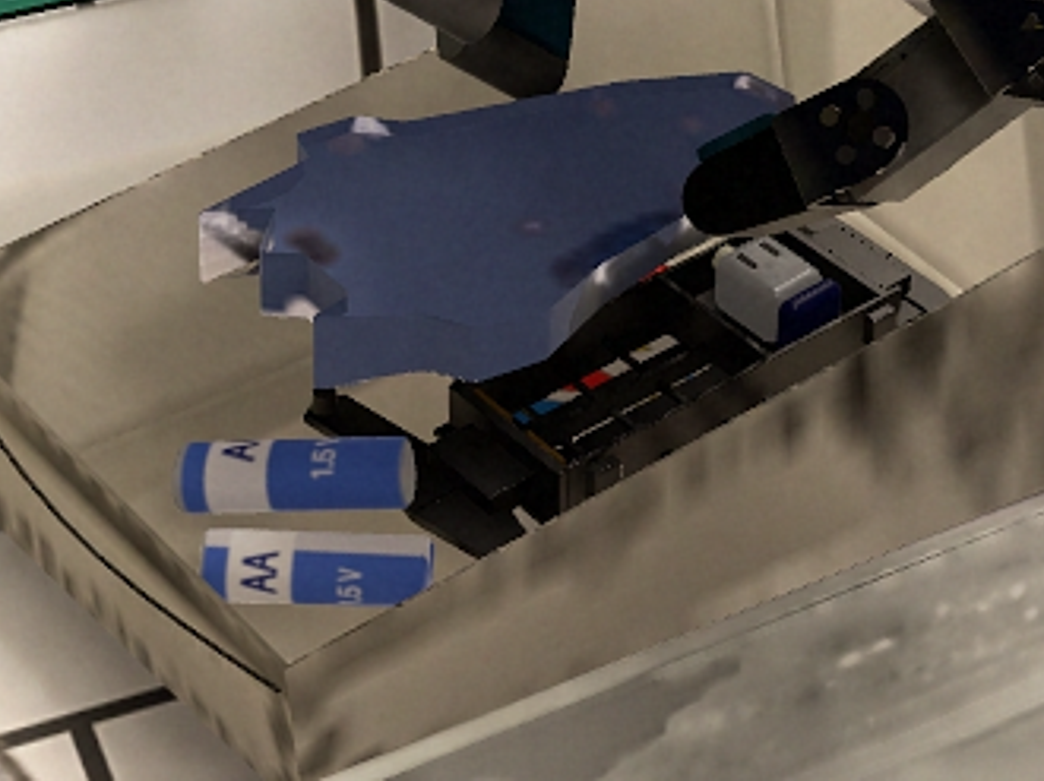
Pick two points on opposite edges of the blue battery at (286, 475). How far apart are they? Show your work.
Real size ≈ 5.0 cm
Endpoints: (171, 478), (414, 472)
Size in the image = √((414 − 171)² + (478 − 472)²) = 243 px
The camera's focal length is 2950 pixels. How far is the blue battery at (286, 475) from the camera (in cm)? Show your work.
Depth = focal length × real size ÷ size in the image = 2950 × 5.0 ÷ 243 = 60.7 cm
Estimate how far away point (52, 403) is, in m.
0.62
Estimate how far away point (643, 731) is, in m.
0.54
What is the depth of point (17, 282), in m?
0.62
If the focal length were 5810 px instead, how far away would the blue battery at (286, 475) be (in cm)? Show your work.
Depth = focal length × real size ÷ size in the image = 5810 × 5.0 ÷ 243 = 119.5 cm
